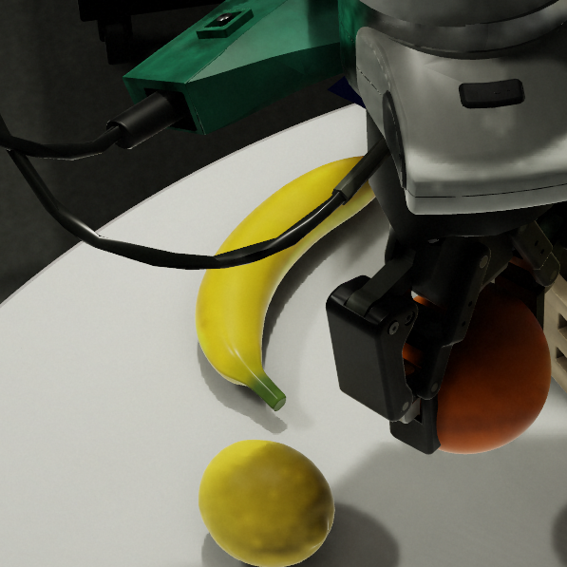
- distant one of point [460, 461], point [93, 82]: Point [93, 82]
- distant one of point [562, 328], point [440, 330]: Point [562, 328]
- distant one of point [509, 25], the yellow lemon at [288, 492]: The yellow lemon at [288, 492]
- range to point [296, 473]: 0.87 m
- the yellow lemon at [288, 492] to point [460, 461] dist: 0.11 m
